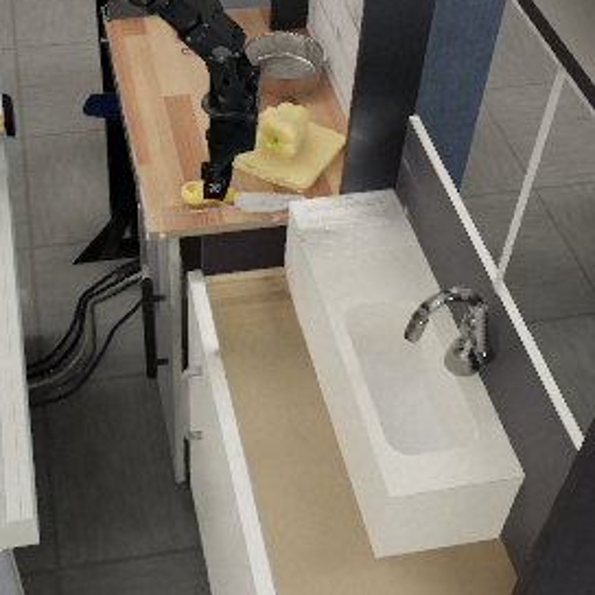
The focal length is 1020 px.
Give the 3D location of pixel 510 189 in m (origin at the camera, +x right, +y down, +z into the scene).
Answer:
(0.385, -0.199, 1.910)

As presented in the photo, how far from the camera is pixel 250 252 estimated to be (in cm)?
109.0

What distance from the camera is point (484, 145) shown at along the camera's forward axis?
6.537 feet

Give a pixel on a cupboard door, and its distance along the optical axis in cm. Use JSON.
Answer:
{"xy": [235, 558], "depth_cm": 98.7}

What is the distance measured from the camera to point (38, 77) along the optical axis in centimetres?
205.6

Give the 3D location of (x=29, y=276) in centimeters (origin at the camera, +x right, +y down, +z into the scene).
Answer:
(-44.9, -3.5, 168.2)

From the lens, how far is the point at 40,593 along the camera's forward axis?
130.8 cm

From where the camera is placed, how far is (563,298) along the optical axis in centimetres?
173.1

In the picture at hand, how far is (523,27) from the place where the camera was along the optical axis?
2.280 m

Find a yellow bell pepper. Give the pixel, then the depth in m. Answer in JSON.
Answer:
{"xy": [274, 136], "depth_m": 1.091}

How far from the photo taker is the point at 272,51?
124.8 cm

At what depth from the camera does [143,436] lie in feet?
4.871
